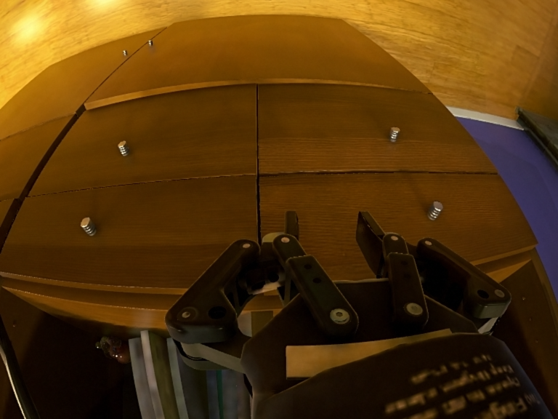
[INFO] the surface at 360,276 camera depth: 19.8 cm
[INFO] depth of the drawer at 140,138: 31.0 cm
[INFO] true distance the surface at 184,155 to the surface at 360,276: 23.0 cm
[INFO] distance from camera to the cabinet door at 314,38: 58.8 cm
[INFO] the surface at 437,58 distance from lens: 97.9 cm
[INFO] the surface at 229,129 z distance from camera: 31.5 cm
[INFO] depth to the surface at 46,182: 26.4 cm
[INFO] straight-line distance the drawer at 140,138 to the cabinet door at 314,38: 54.3 cm
